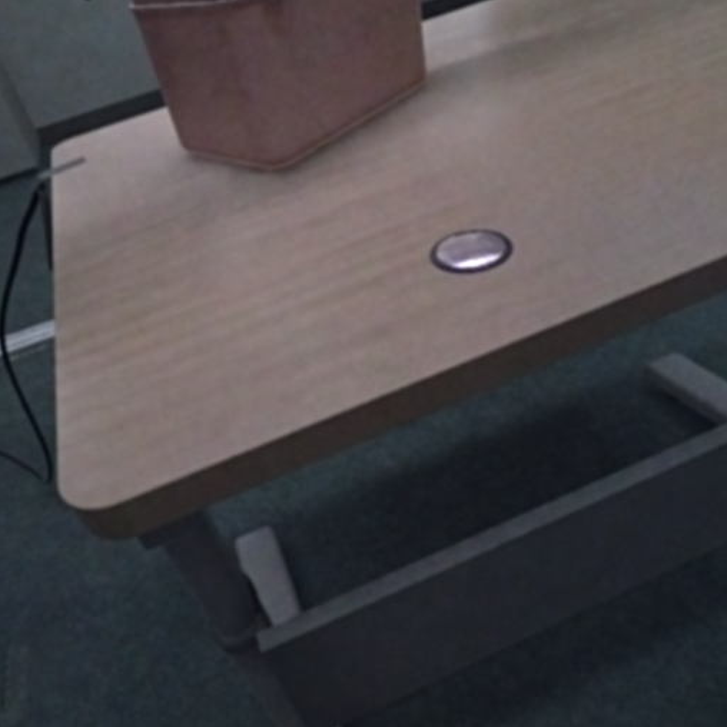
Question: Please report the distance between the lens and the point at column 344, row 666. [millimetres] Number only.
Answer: 442

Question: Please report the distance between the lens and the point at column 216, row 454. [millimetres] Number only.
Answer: 279

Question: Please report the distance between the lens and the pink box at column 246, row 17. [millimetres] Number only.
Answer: 449

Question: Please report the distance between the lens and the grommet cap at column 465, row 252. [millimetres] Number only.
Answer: 367

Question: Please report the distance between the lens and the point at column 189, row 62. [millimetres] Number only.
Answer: 502

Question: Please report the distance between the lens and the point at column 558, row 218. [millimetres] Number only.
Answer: 386

